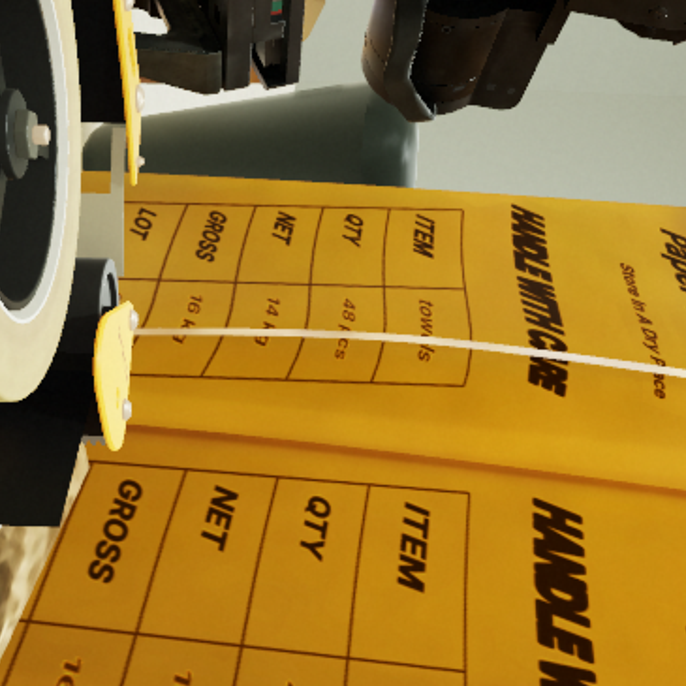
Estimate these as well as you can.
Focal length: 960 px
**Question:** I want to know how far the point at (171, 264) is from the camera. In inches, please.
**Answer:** 48.7in

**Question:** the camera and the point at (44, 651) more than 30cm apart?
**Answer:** Yep

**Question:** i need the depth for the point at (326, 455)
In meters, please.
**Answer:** 1.002m

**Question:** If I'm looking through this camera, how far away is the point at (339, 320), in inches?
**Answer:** 44.0in

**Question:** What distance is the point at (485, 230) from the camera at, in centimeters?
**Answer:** 133.5cm

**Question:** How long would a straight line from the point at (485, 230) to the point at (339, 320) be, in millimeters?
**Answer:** 321mm

